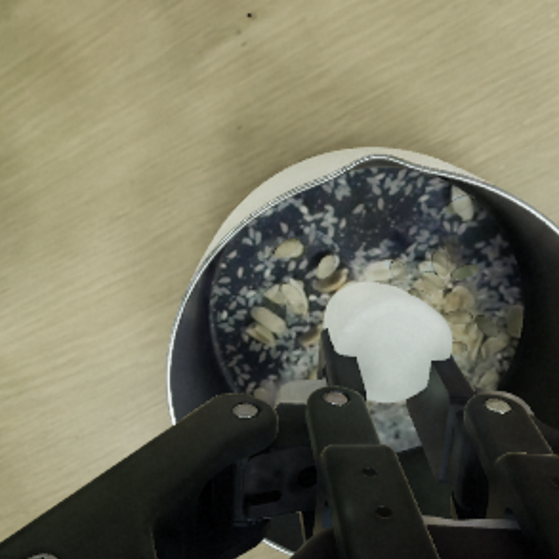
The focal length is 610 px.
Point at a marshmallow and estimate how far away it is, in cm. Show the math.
Location: (378, 340)
Endpoints: (355, 356), (431, 307)
Size in the image = sqrt((431 - 355)^2 + (356 - 307)^2) = 90 px
Actual size: about 2.2 cm
Depth = focal length * actual size / size in the image = 610 * 2.2 / 90 = 14.9 cm
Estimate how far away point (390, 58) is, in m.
0.27
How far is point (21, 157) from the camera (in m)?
0.29
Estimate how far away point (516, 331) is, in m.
0.29
